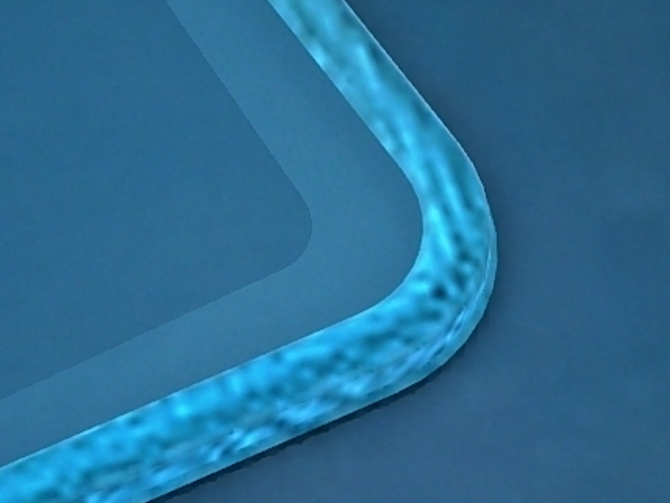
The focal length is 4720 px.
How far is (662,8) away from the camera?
24.64 inches

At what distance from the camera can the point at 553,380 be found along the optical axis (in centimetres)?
59.0

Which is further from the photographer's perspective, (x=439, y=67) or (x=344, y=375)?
(x=439, y=67)

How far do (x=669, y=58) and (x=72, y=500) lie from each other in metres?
0.108

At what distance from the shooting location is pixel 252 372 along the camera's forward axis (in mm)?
580

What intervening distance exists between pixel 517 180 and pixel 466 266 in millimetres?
21

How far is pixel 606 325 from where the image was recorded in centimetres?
59.6

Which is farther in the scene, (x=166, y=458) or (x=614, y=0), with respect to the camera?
(x=614, y=0)

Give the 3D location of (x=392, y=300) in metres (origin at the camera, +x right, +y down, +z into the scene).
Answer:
(0.007, 0.006, 0.587)

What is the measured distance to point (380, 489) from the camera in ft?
1.901

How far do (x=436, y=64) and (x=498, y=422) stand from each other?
0.056 metres

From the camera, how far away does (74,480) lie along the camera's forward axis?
56.9 cm

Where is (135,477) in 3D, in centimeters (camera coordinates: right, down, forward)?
(-2.4, 2.7, 57.1)

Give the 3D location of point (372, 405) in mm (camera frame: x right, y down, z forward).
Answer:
(5, 19, 586)

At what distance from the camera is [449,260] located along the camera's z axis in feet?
1.940

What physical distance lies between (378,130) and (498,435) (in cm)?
4.5

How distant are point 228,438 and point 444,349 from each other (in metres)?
0.032

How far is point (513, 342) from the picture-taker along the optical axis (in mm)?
593

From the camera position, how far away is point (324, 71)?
60.9 cm
